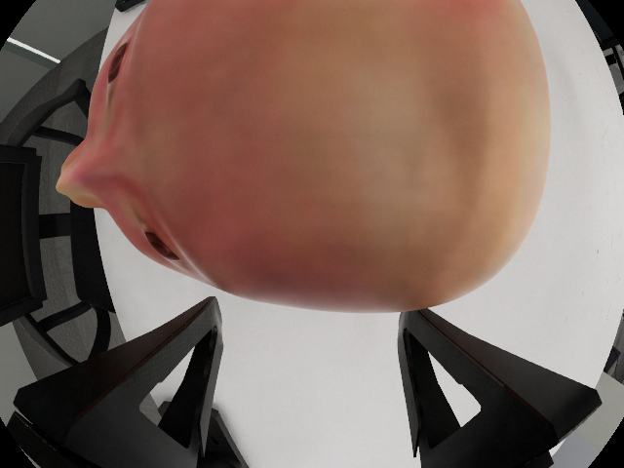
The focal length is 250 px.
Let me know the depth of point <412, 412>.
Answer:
The camera depth at point <412, 412> is 6.9 cm.
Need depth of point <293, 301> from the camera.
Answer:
Point <293, 301> appears at a camera distance of 6.6 cm.
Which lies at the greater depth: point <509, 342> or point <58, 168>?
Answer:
In this photo, of point <509, 342> and point <58, 168>, the more distant one is point <58, 168>.
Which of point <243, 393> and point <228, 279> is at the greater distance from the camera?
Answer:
Of point <243, 393> and point <228, 279>, the more remote from the camera is point <243, 393>.
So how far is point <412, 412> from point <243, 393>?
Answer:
distance from point <412, 412> to point <243, 393> is roughly 17.2 cm
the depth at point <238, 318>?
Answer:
From the lens, point <238, 318> is about 17.7 cm away.
